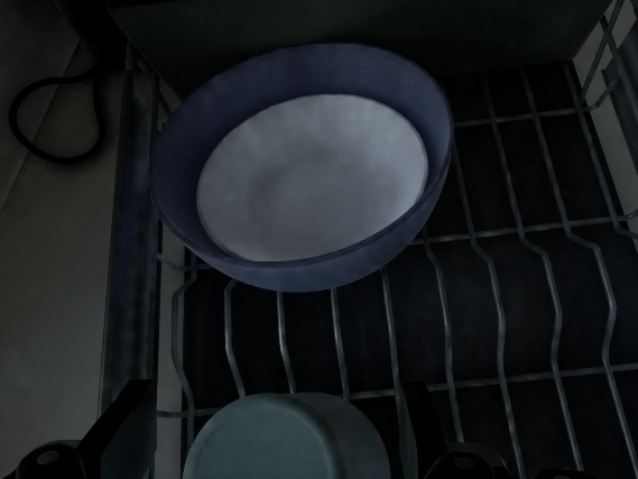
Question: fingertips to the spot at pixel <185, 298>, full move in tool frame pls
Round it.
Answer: Left by 9 cm; down by 4 cm; forward by 21 cm.

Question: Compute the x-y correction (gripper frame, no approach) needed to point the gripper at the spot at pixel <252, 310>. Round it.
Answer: Left by 4 cm; down by 4 cm.

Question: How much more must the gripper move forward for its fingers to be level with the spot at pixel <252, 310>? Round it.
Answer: About 21 cm.

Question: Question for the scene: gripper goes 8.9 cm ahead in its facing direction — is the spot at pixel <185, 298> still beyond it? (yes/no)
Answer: Yes.

